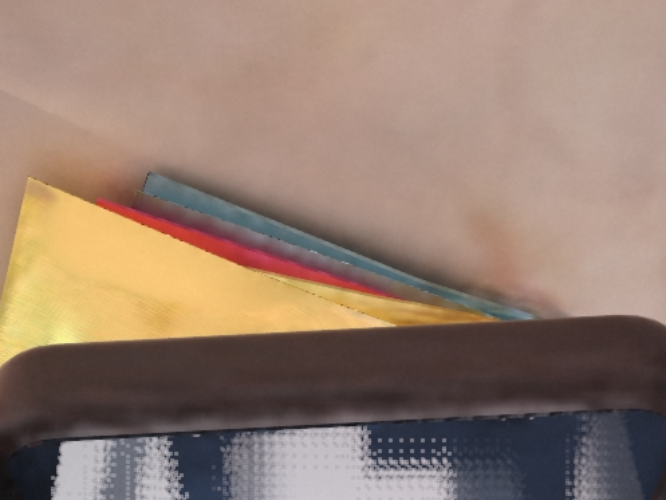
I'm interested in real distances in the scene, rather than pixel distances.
(1) Distance, pixel (142,341) to pixel (554,146)? Reply in plain English.
Solution: Roughly 155 mm in a straight line.
(2) What distance separates pixel (458,256) from the camera? Reply in plain English.
Solution: Maybe 262 mm.
(3) How much distance separates the camera from pixel (308,118)? Reply in plain English.
Solution: I'd estimate 220 mm.
(4) Camera-to-pixel (142,341) range? Reply in plain English.
Solution: 99 mm, roughly.
(5) How far is it from pixel (308,118) over to pixel (458,256)? Reply in plain English.
Solution: That's roughly 68 mm.
(6) How far away from the viewer does pixel (492,211) sit? Reply in plain English.
Solution: About 248 mm from the camera.
(7) Is the gap between the camera and pixel (38,6) smaller than 440 mm?
Solution: Yes
